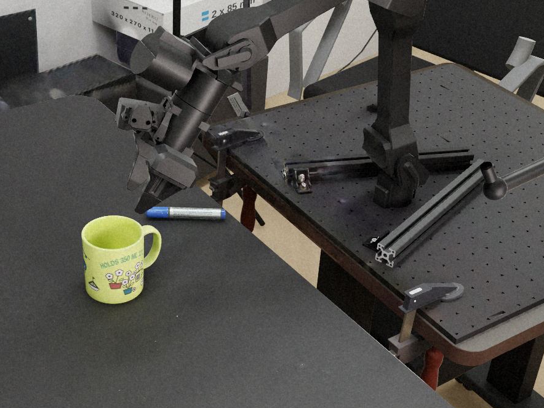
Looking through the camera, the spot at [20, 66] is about 2.6 m away.
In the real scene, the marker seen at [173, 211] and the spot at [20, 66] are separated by 1.3 m, point to point.
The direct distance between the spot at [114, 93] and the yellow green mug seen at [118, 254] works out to 1.4 m.
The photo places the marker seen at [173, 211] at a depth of 1.5 m.
